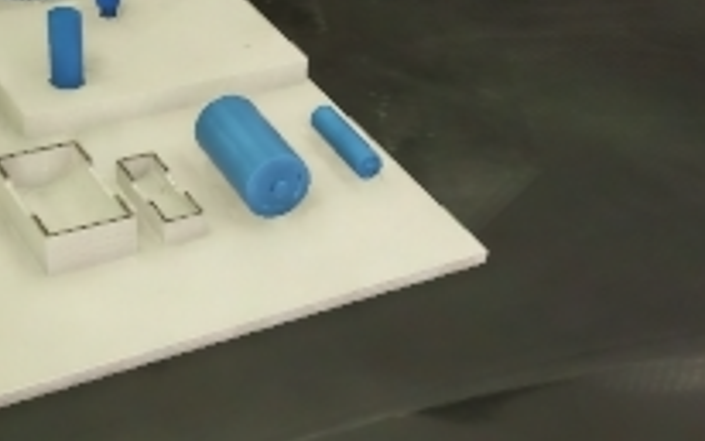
nearest to cam (the surface at (494, 87)|the large blue cylinder at (234, 131)) ... The large blue cylinder at (234, 131)
closest between the surface at (645, 199) and the surface at (528, 353) ... The surface at (528, 353)
camera distance difference the surface at (367, 5) vs the thin blue rod at (371, 169) ... 6.7 inches
spatial distance the large blue cylinder at (234, 131) to the surface at (528, 353) ... 6.7 inches
the surface at (405, 261) observed depth ... 26.0 inches
range to the blue peg at (70, 32) ... 28.3 inches
camera depth of the surface at (528, 220) ... 27.8 inches
camera range to the surface at (121, 83) ... 29.3 inches
